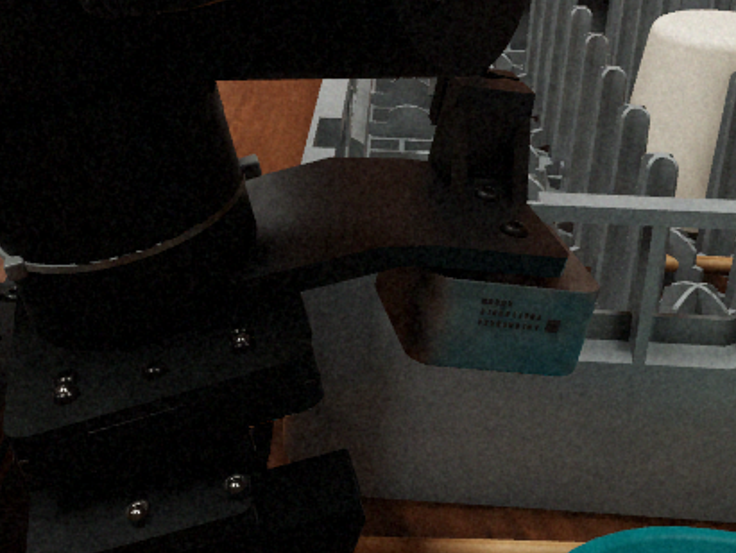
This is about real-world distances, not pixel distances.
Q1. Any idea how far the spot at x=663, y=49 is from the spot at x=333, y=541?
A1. 35.1 centimeters.

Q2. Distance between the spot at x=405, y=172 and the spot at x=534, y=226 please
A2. 3.6 centimeters.

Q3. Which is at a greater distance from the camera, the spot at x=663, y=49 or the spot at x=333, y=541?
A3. The spot at x=663, y=49.

